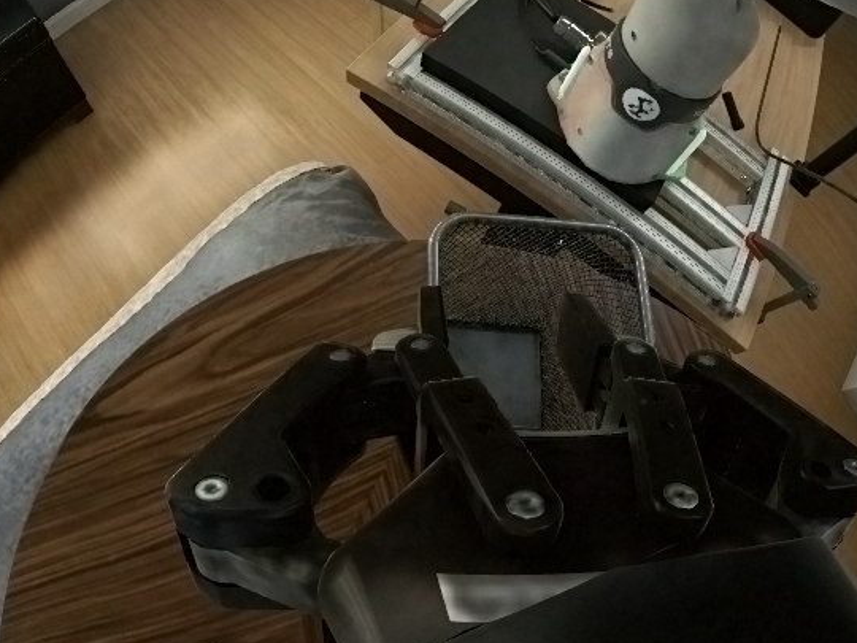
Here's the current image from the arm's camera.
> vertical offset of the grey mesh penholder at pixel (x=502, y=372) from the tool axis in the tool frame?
down 0.091 m
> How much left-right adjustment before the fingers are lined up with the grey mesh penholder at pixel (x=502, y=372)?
right 0.028 m
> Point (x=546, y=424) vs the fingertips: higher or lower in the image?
lower
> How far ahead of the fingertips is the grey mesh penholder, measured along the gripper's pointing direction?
approximately 0.115 m
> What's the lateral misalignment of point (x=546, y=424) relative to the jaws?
right 0.053 m
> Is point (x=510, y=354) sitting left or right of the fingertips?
right
